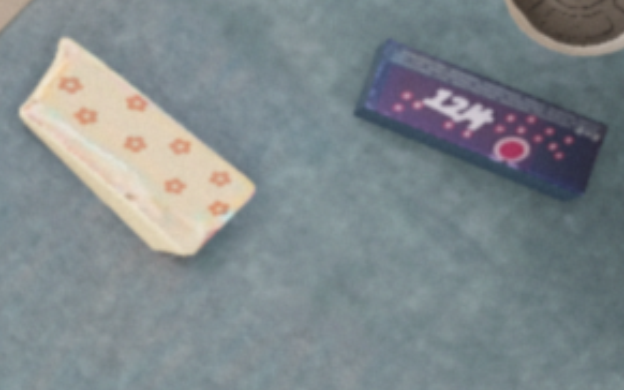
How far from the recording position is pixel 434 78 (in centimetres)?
109.4

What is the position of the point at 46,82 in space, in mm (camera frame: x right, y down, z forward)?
(-175, -74, 1053)

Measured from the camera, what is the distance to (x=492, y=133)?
3.600 ft

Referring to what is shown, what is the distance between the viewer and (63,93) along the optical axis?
3.455ft

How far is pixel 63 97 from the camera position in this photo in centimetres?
105.3

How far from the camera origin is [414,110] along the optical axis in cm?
108.9

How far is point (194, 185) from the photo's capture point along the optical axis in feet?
3.487

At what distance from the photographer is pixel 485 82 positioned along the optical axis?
1.100m

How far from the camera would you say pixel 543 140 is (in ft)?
3.620

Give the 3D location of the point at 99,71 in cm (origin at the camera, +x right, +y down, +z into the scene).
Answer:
(-14.0, -8.2, 105.9)

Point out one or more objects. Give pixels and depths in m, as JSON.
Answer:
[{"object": "cream flower-patterned container", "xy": [106, 125], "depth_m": 1.056}, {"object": "dark blue box", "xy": [498, 116], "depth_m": 1.099}]
